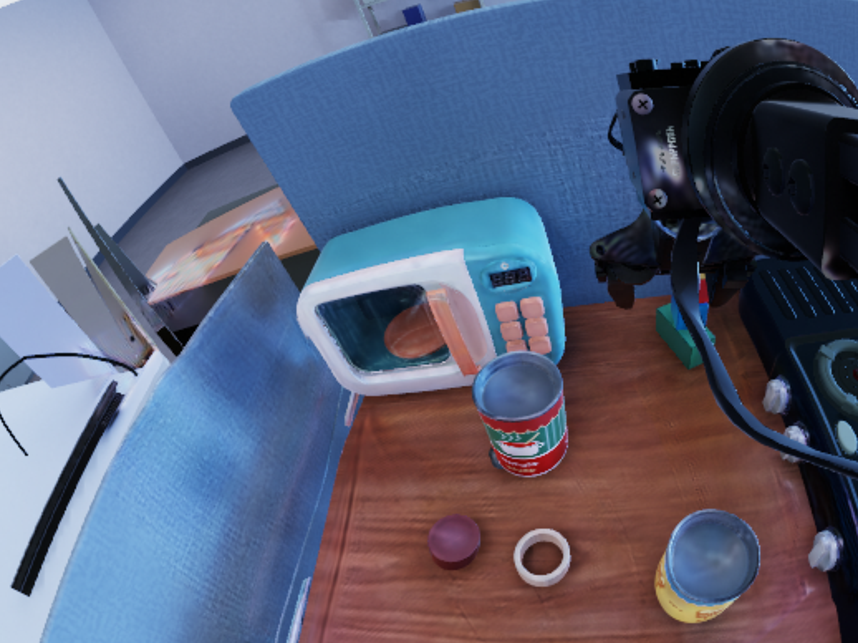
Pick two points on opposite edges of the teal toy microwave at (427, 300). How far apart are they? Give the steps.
Actual span ≈ 16.7 cm
Endpoints: (406, 215), (449, 387)
Apparent span = sqrt((449 - 406)^2 + (387 - 215)^2) = 177 px
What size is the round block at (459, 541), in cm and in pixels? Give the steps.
Actual span ≈ 4.0 cm
Endpoints: (427, 541), (480, 541)
Apparent span = 480 - 427 = 53 px
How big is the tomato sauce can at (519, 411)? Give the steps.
Actual span ≈ 10.3 cm
Endpoints: (513, 351), (526, 477)
Apparent span = sqrt((526 - 513)^2 + (477 - 351)^2) = 127 px
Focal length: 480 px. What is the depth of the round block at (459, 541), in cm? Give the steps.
Depth = focal length * actual span / apparent span = 480 * 4.0 / 53 = 36.2 cm
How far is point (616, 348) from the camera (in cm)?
43.2
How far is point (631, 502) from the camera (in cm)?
33.3
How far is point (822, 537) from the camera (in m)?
0.225
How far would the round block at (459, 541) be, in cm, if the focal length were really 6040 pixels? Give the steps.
Depth = focal length * actual span / apparent span = 6040 * 4.0 / 53 = 455.8 cm
